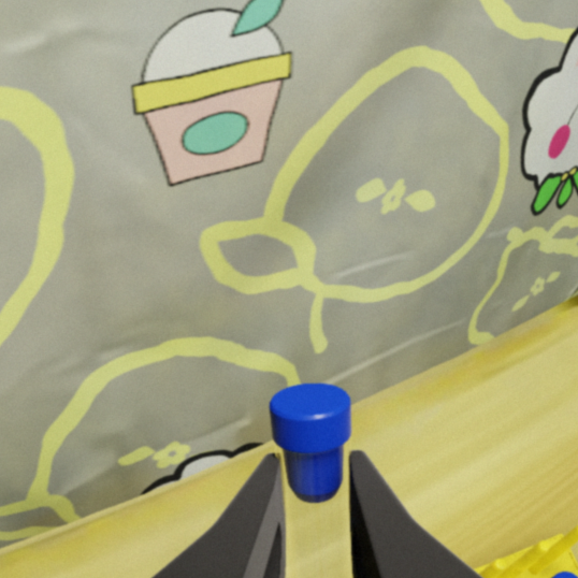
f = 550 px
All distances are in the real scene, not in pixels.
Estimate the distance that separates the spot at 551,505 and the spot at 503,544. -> 5.8 centimetres
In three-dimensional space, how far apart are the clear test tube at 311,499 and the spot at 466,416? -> 35.9 centimetres
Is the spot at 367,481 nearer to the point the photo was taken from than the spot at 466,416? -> yes
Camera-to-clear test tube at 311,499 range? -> 10.1 centimetres
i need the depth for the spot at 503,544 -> 34.0 centimetres
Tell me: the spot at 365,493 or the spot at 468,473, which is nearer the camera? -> the spot at 365,493
